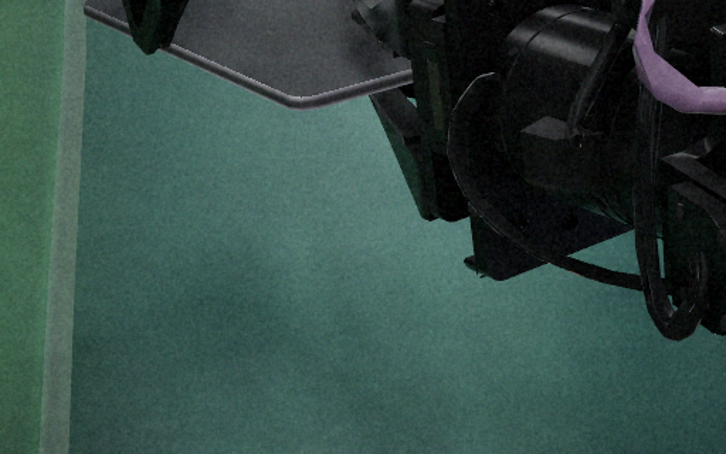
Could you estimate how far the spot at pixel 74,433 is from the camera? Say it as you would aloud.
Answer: eight hundred ninety-two millimetres
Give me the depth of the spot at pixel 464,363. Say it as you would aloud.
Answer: nine hundred twenty-six millimetres
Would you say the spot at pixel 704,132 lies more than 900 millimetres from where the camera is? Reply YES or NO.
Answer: NO
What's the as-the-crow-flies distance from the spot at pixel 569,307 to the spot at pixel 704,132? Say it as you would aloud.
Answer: three hundred fifteen millimetres
